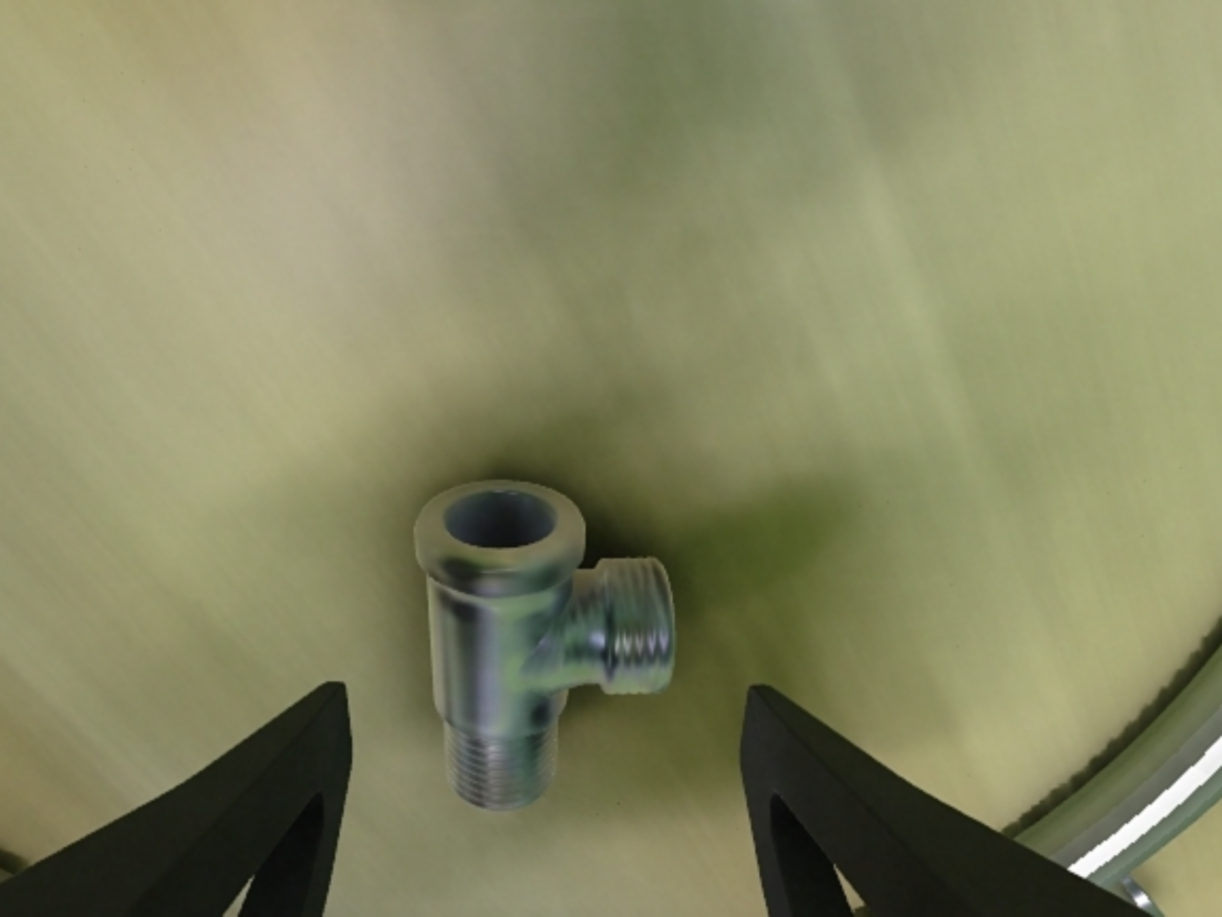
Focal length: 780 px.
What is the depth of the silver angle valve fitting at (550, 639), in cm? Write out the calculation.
True size ≈ 3.9 cm
Edge pixels: (430, 654), (674, 624)
Size in pixels = √((674 − 430)² + (654 − 624)²) = 246 px
Depth = focal length × true size / size in pixels = 780 × 3.9 / 246 = 12.4 cm
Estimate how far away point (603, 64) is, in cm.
10.8
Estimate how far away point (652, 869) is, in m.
0.170
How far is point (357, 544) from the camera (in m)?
0.138
